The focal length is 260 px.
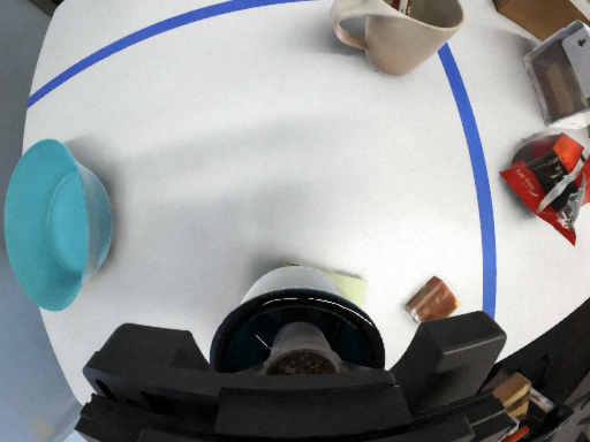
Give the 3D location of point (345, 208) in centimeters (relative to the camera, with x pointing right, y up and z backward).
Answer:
(4.6, 1.1, -23.4)

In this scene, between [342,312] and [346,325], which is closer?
[342,312]

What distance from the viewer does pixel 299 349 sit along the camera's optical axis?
0.415 ft

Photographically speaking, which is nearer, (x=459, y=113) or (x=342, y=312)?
(x=342, y=312)

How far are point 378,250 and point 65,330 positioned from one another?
0.419 metres

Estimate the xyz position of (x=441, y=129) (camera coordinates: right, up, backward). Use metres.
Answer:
(0.157, 0.098, -0.233)

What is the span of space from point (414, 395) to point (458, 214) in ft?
0.793

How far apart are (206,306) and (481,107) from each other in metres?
0.381

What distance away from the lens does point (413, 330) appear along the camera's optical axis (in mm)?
237

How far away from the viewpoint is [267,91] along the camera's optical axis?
23.1 centimetres

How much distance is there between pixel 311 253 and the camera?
23.4cm

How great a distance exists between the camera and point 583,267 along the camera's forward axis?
23.9 cm

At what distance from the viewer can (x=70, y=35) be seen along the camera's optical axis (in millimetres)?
225

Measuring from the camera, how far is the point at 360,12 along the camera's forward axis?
142mm

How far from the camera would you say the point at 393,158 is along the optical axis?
0.765ft

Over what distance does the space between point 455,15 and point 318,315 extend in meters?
0.290

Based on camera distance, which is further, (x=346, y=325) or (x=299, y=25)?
(x=299, y=25)
